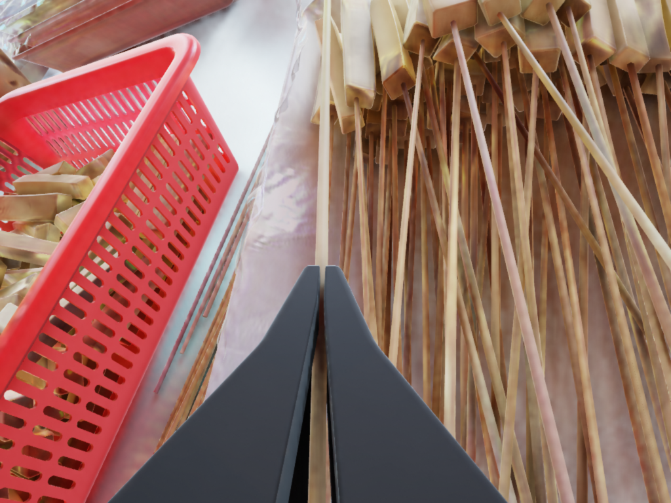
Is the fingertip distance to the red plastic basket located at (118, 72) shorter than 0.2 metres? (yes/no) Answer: no
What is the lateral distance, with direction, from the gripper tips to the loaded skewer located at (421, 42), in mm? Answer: right by 47 millimetres
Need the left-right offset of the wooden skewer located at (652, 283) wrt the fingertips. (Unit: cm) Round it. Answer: right by 9 centimetres
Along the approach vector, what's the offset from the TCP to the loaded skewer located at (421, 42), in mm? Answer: approx. 183 millimetres
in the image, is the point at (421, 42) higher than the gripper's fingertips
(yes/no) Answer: yes
